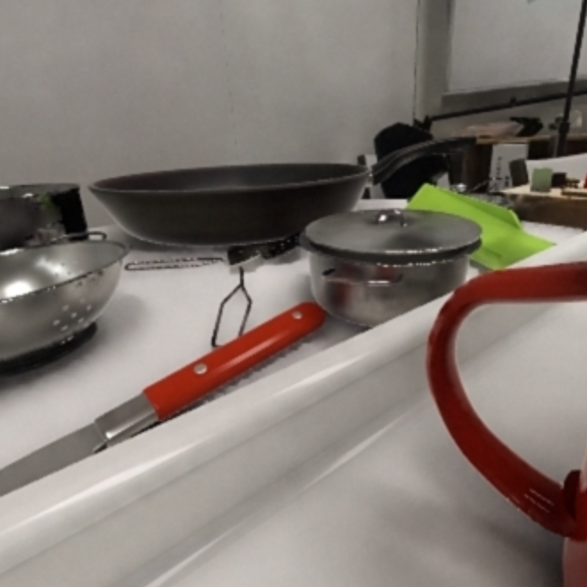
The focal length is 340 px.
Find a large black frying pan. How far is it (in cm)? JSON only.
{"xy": [210, 223], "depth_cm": 28.4}
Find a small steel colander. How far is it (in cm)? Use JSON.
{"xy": [18, 319], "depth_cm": 12.4}
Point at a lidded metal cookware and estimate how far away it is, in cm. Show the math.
Position in the image: (445, 237)
Endpoints: (306, 231), (481, 231)
Span in pixels = 481 − 306 = 175 px
Real span ≈ 9.6 cm
Depth = focal length × real span ÷ span in pixels = 340 × 9.6 ÷ 175 = 18.7 cm
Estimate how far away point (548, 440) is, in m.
0.099
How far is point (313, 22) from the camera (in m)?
1.181
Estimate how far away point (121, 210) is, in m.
0.298
